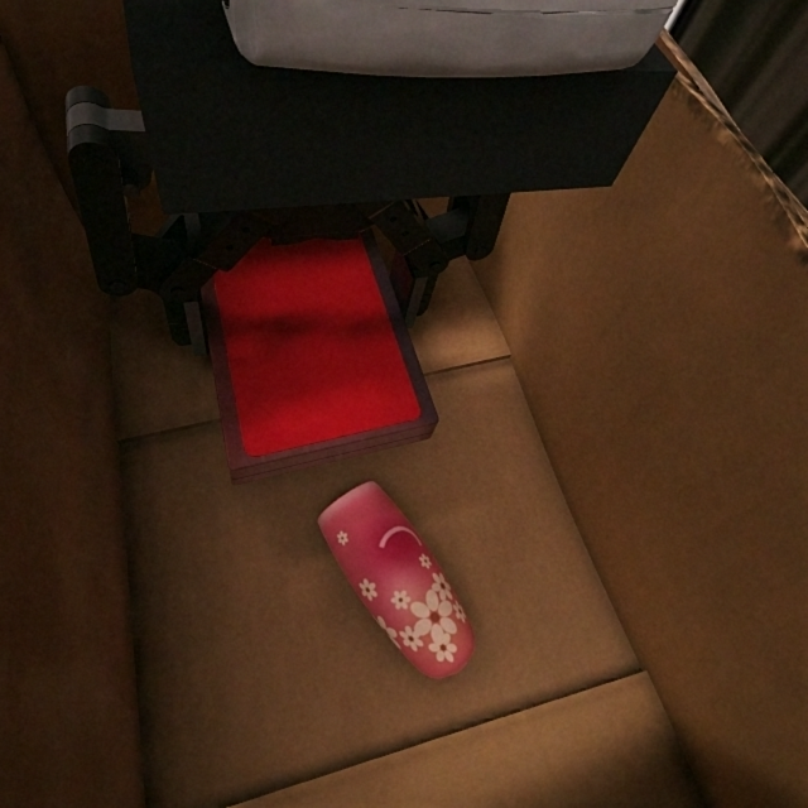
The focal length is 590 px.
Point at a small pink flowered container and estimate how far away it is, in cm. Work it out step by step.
Location: (397, 602)
Edges: (342, 496), (459, 671)
Size in pixels = sqrt((459 - 342)^2 + (671 - 496)^2) = 211 px
True size: about 7.7 cm
Depth = focal length * true size / size in pixels = 590 * 7.7 / 211 = 21.5 cm
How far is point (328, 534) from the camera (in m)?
0.23
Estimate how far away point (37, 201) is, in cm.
21.0
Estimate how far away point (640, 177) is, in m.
0.19
